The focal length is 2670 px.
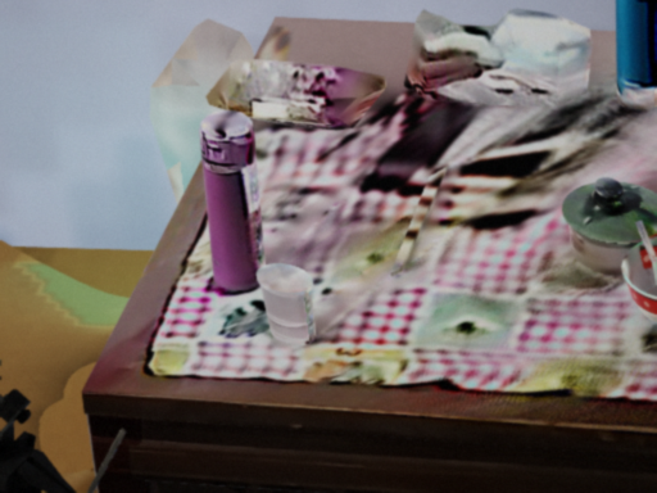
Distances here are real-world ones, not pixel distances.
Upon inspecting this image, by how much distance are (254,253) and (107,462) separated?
50.2cm

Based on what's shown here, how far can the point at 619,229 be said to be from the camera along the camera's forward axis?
3.222 metres

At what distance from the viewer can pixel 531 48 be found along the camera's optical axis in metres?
3.613

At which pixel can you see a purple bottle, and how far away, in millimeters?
(234,239), 3260 millimeters

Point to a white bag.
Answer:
(528, 44)

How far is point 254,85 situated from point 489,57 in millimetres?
323

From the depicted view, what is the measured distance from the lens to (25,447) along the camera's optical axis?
294.6cm

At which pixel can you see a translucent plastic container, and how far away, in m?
[288, 289], 3.135 m

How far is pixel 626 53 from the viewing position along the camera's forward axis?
359.2cm

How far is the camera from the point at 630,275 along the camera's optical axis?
10.464 ft

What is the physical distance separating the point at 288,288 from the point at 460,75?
2.062 ft

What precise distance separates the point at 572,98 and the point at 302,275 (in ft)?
2.189

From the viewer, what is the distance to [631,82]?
11.845 feet

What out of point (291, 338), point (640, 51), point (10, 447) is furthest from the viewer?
point (640, 51)

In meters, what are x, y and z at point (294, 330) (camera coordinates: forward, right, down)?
(3.170, -0.040, 0.100)

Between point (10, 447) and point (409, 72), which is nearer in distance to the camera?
point (10, 447)

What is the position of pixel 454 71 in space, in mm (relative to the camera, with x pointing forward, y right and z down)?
(3649, 173, -239)

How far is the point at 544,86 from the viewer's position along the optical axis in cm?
363.8

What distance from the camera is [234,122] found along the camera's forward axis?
320.3cm

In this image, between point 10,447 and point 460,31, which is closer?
point 10,447
